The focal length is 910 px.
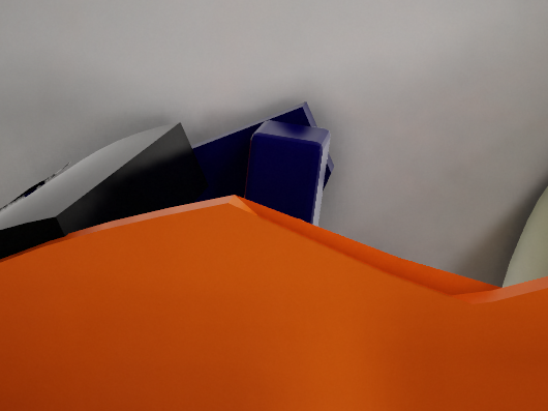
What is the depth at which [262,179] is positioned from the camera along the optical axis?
5.40 inches

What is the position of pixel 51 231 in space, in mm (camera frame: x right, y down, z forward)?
(-25, 3, 102)

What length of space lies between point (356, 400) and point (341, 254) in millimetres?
17

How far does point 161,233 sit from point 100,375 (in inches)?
0.75

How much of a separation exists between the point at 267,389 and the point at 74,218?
1.15 inches

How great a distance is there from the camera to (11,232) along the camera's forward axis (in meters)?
0.102

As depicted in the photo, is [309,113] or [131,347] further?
[309,113]

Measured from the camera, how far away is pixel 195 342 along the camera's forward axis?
0.100 meters

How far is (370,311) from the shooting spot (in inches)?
3.76

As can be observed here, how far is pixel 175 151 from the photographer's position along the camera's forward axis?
14.1 cm

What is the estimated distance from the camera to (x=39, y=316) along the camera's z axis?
0.337 ft

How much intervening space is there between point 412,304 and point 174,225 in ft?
0.087

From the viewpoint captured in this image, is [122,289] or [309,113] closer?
[122,289]

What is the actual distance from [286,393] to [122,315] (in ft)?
0.066

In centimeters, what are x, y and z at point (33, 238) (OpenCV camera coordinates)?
(-2.7, 0.4, 10.2)

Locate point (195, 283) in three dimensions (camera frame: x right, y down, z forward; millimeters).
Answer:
(-8, 8, 98)

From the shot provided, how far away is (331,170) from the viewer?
14.6cm

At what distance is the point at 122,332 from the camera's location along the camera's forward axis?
0.101m

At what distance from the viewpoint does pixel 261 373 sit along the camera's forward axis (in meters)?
0.100
